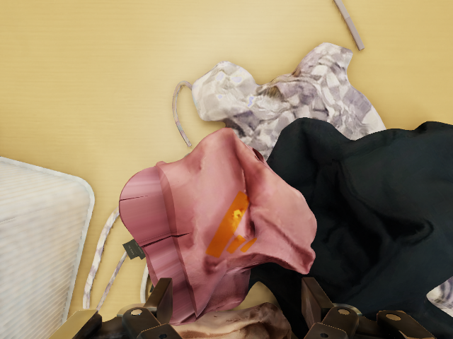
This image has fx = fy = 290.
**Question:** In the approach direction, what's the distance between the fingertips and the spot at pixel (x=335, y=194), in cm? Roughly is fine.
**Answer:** Looks like 7 cm.

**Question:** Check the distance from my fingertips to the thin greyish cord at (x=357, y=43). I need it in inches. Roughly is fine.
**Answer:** About 11 in.

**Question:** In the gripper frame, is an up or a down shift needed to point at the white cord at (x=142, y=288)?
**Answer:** For pointing at the white cord at (x=142, y=288), the required vertical shift in the end effector's frame is down.

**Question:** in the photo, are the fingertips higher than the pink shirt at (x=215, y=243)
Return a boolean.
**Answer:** False.

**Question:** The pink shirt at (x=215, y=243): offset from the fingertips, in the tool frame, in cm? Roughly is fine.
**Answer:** It's 1 cm to the left, 2 cm up and 4 cm forward.

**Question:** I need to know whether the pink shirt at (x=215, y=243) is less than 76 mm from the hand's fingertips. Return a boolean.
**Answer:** True

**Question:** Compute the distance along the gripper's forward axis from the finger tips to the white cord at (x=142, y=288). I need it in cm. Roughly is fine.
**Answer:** That'd be 13 cm.

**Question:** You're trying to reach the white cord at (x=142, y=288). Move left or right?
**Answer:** Left.

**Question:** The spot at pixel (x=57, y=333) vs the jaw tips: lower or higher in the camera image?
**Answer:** In the camera image, the spot at pixel (x=57, y=333) appears lower than the jaw tips.

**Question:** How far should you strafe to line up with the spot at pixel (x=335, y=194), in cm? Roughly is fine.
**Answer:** About 9 cm to the right.

